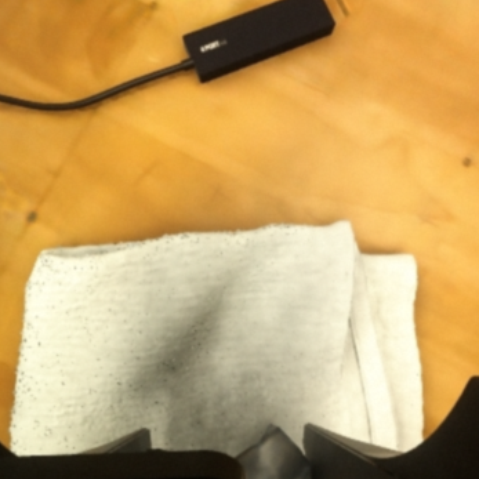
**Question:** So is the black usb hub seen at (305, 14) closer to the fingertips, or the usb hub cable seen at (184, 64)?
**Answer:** The usb hub cable.

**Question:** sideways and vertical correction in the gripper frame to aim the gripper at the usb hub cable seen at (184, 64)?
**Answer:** 2.2 cm left / 15.5 cm up.

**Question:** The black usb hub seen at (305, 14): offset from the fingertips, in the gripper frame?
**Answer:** 5.2 cm right / 18.5 cm up / 14.1 cm forward.

